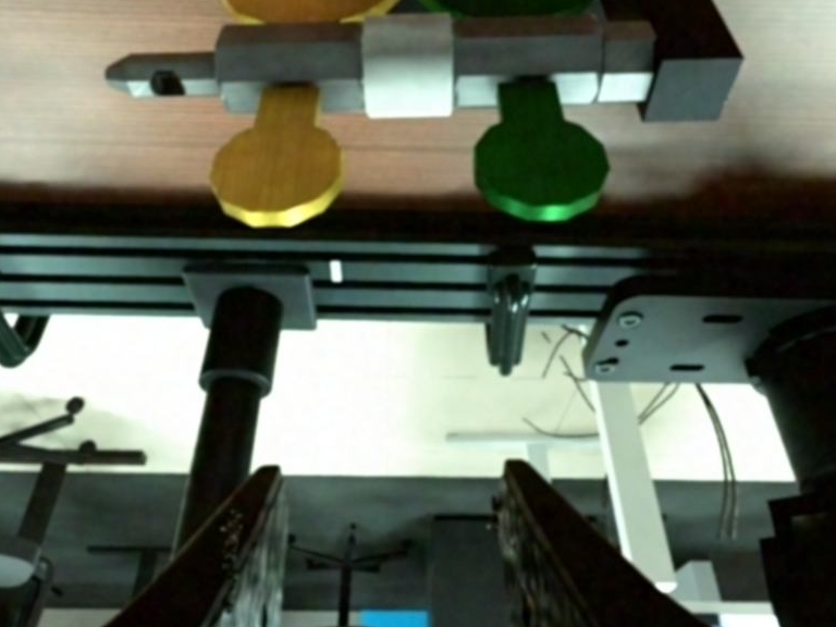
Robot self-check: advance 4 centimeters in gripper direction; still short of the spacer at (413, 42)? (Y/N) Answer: Y.
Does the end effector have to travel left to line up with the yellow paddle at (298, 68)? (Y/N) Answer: Y.
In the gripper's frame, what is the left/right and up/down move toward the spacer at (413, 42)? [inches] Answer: 0.2 inches to the right, 2.2 inches up.
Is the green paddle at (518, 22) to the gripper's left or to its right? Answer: Right.
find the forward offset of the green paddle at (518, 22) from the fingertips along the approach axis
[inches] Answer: 2.6 inches.
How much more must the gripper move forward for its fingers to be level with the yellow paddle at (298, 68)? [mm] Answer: 63 millimeters.
